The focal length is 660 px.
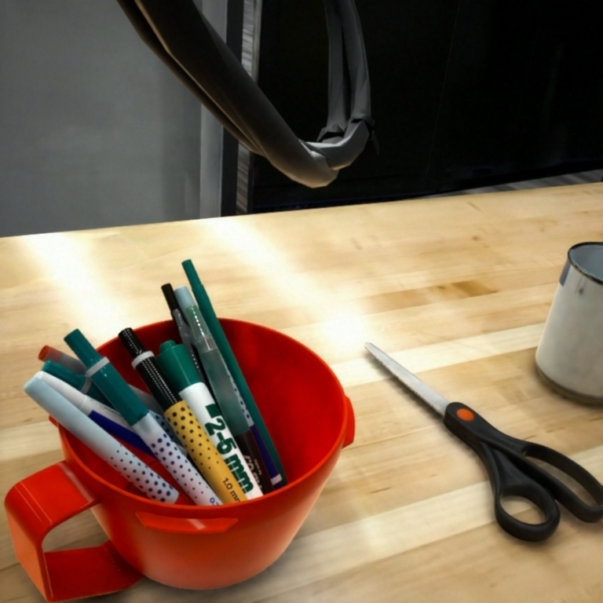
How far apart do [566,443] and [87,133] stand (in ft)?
4.36

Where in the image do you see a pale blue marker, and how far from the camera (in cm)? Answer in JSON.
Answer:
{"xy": [139, 472], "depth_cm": 30.1}

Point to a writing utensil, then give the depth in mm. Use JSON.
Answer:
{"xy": [231, 399], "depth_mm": 349}

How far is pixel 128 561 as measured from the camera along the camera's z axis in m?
0.32

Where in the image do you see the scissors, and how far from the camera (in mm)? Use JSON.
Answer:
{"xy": [528, 480], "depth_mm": 391}

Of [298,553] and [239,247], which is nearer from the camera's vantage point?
[298,553]

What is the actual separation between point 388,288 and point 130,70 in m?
1.04

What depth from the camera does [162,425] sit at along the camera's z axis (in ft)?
1.09

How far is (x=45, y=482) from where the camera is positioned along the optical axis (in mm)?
276

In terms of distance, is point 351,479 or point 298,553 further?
point 351,479

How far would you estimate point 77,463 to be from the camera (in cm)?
27.6

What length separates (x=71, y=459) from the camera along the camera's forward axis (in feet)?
0.92

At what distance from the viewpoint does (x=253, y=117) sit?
0.291ft

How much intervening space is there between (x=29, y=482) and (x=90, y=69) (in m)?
1.31

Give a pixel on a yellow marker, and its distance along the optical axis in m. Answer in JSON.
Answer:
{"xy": [222, 489], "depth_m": 0.319}

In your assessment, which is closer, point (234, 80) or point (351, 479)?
point (234, 80)

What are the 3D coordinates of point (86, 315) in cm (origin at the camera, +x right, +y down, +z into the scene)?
(-16.5, 1.1, 50.6)

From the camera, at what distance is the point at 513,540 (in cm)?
36.6

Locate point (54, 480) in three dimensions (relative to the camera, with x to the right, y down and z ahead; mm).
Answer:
(-104, 76, 278)

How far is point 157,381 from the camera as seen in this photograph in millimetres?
335

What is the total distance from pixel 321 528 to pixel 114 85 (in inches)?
50.39
